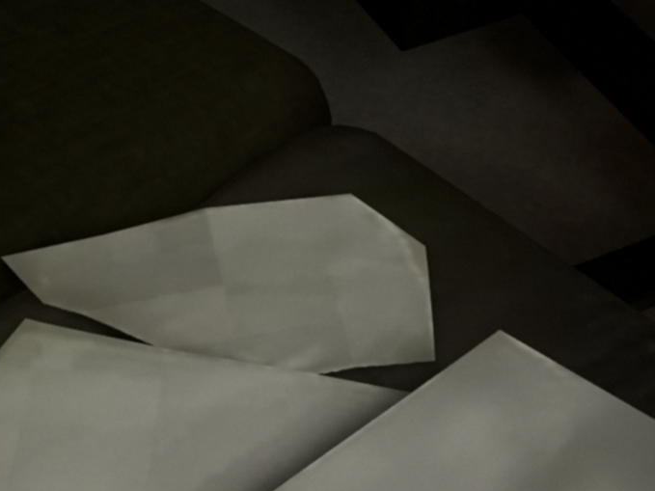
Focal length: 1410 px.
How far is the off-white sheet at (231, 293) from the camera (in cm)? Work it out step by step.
Real size ≈ 22.5 cm
Endpoints: (68, 310), (428, 274)
Size in pixels = √((428 - 68)² + (310 - 274)²) = 362 px
Depth = focal length · real size / size in pixels = 1410 · 22.5 / 362 = 87.6 cm
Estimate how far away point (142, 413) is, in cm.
81.7
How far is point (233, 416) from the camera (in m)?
0.814
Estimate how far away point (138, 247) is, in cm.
89.5
